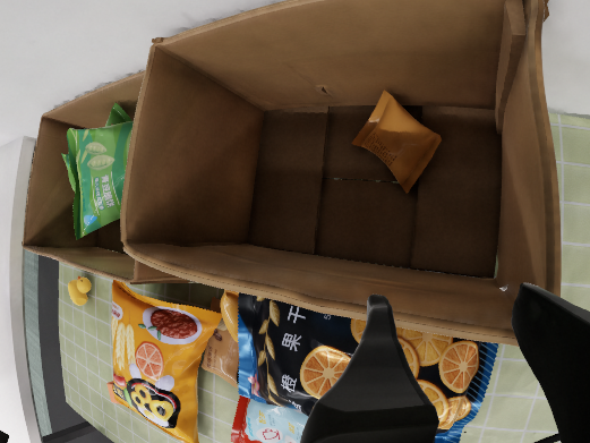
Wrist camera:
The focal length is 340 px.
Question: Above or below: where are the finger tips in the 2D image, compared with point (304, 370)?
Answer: Above.

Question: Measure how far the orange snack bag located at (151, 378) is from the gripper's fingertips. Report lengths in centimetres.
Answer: 35.9cm.

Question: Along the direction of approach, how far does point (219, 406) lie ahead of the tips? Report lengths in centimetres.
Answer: 18.9cm.

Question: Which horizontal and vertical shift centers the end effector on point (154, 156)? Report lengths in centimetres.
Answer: Left 18.6cm / up 3.9cm.

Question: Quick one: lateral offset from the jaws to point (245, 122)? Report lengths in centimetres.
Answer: Left 13.8cm.

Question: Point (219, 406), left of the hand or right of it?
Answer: Left.

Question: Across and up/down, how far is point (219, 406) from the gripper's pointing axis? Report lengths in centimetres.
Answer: Left 18.2cm / down 29.0cm.

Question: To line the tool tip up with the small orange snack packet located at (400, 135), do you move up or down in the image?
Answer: Up.

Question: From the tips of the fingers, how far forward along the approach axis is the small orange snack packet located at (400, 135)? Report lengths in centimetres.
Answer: 20.1cm.

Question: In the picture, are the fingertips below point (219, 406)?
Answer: No.

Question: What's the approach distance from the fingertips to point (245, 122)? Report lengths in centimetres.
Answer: 26.7cm.

